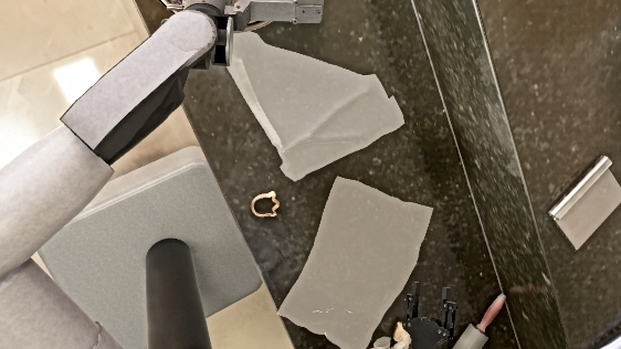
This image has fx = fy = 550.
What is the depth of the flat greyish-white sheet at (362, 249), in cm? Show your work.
Real size ≈ 31.4 cm
Endpoints: (326, 335), (387, 194)
Apparent size = √((387 - 326)² + (335 - 194)²) = 154 px
Distance = focal length · real size / apparent size = 550 · 31.4 / 154 = 112.1 cm
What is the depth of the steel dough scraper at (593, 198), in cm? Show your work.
Real size ≈ 15.2 cm
Endpoints: (561, 232), (614, 176)
Apparent size = √((614 - 561)² + (232 - 176)²) = 77 px
Distance = focal length · real size / apparent size = 550 · 15.2 / 77 = 108.6 cm
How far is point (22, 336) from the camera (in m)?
0.557
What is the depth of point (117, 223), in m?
1.540
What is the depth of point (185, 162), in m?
1.599
